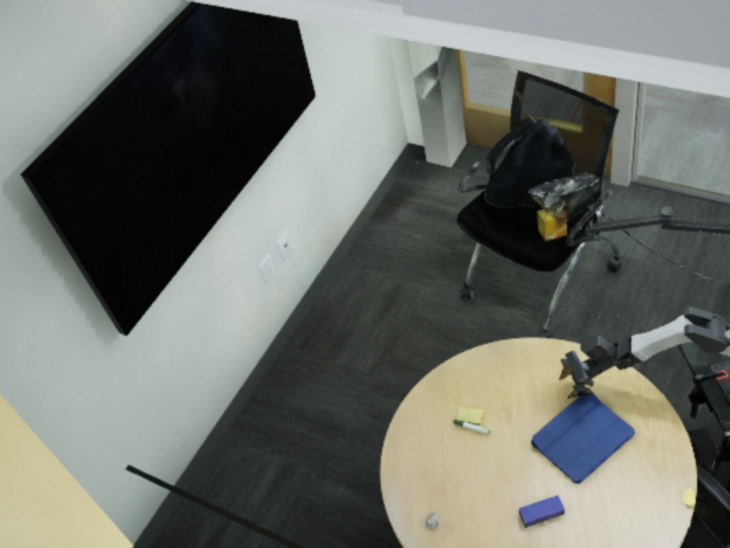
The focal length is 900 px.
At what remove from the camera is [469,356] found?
9.881ft

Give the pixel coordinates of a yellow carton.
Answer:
[548,230]

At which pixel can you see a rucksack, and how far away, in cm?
[538, 143], 352.7 cm

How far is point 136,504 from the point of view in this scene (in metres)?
3.404

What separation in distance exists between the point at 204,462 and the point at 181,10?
183.8 cm

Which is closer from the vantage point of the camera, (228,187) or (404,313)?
(228,187)

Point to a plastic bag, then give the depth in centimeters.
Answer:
[566, 196], 348.4 centimeters

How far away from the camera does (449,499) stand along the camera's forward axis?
106.00 inches

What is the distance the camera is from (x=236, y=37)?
9.928 ft

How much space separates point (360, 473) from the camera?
3602 millimetres

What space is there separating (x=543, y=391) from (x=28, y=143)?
1.708 meters

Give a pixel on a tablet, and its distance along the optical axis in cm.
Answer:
[574,440], 273.0 cm

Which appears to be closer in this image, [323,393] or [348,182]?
[323,393]

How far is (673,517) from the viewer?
2540mm

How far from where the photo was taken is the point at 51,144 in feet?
8.145

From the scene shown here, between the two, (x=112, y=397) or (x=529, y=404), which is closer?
(x=529, y=404)

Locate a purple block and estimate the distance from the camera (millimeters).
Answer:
(554,504), 2593 millimeters

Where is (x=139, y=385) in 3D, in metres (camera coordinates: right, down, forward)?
(-0.805, 0.398, 3.219)

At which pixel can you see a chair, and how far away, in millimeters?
[573,118], 3504 millimeters

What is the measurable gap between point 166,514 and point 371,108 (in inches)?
78.98

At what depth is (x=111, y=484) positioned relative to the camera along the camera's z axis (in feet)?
10.613

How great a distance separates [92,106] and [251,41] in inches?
29.03

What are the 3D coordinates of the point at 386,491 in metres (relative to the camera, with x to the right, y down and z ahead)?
(0.067, 0.659, 2.746)
